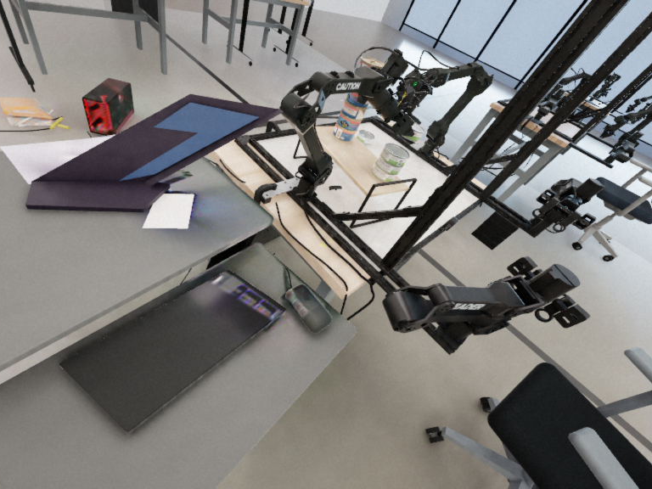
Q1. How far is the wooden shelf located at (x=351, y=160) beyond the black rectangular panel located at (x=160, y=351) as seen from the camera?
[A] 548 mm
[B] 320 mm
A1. [A]

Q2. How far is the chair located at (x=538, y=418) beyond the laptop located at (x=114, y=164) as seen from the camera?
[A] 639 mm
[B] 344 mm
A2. [A]

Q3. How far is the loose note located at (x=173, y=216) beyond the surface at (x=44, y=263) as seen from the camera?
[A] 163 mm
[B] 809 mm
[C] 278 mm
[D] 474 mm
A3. [A]

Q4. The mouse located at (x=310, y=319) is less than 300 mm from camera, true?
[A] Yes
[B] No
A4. [B]

